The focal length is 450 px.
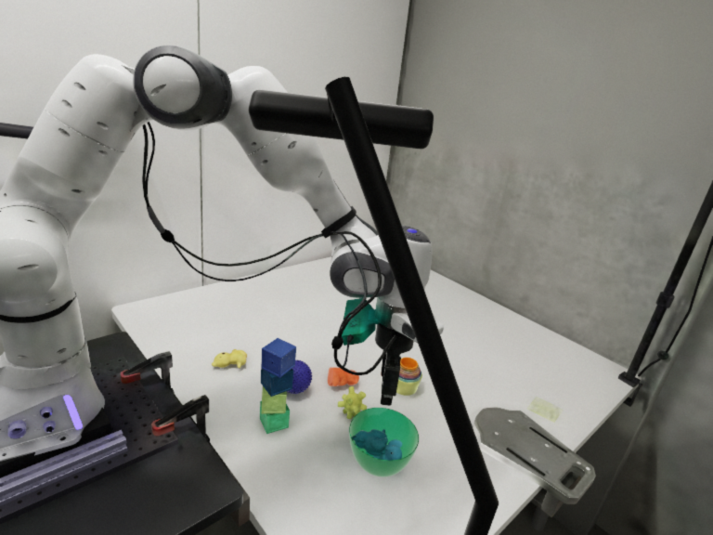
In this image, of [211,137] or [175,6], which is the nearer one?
[175,6]

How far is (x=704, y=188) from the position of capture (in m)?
1.223

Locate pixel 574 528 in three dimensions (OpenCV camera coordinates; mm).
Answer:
(832, 999, 1723)

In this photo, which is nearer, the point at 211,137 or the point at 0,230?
the point at 0,230

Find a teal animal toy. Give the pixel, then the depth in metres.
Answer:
(371, 445), 0.953 metres

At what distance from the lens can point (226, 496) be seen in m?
0.757

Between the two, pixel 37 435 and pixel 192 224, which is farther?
pixel 192 224

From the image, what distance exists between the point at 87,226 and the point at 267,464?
874mm

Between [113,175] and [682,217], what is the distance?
162.8 centimetres

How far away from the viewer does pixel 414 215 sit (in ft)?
6.650

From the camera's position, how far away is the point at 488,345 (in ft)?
4.908

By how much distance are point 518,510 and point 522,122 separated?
121.6 centimetres

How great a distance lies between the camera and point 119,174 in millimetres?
1311

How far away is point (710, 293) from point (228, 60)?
1624 millimetres

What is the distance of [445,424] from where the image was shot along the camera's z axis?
113.4cm

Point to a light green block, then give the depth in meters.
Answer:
(278, 401), 1.013 meters

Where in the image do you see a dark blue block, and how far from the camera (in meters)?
(267, 378), 0.994 meters

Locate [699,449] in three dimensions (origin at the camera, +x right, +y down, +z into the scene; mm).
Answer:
(1109, 587, 1457)

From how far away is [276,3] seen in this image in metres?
1.420

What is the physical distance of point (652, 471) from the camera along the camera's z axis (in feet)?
5.181
